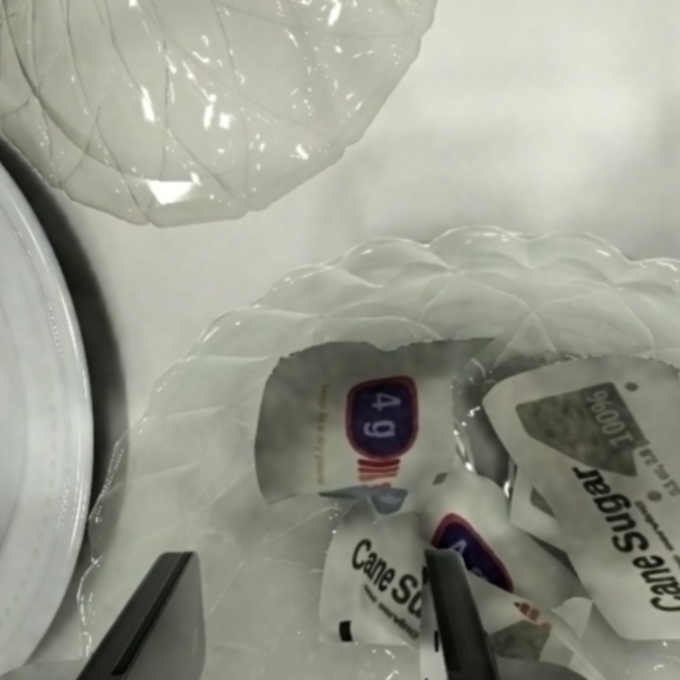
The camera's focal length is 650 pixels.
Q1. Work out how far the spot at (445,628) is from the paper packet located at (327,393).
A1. The distance is about 0.044 m.

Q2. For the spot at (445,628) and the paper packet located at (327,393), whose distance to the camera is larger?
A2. The paper packet located at (327,393) is more distant.

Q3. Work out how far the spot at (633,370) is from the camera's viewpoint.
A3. It's roughly 0.099 m from the lens.

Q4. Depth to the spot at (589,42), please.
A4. 0.126 m.

